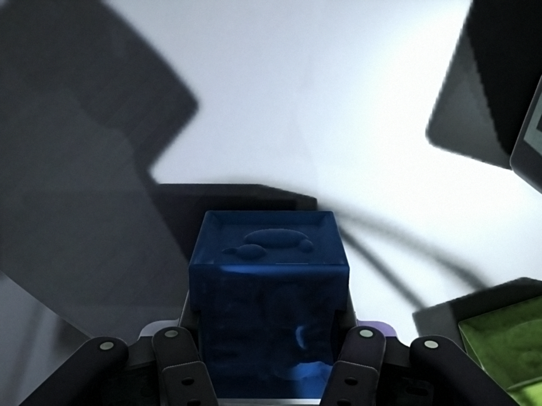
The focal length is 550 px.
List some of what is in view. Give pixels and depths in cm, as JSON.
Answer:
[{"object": "blue block", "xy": [254, 348], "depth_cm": 19.6}]

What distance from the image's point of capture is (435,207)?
0.246 metres

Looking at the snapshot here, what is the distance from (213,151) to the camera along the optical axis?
0.776ft

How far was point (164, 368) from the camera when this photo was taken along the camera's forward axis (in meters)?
0.150

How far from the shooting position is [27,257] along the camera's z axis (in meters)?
0.253

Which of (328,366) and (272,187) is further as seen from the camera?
(272,187)

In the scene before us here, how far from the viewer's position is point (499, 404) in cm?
14.0

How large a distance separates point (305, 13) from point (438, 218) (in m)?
0.106

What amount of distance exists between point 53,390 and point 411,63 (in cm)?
17.5

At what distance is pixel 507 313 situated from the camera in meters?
0.259

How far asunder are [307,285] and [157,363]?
56mm

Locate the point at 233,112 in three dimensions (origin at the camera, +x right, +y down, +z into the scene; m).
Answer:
(-0.016, -0.038, 0.231)

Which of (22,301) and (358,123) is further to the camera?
(22,301)

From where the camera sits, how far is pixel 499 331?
9.97 inches

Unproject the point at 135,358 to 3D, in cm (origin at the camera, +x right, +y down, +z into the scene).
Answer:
(-4.1, 4.7, 16.8)

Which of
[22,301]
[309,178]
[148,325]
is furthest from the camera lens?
[22,301]

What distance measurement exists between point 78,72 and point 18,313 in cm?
60.7

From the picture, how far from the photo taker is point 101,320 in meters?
0.264
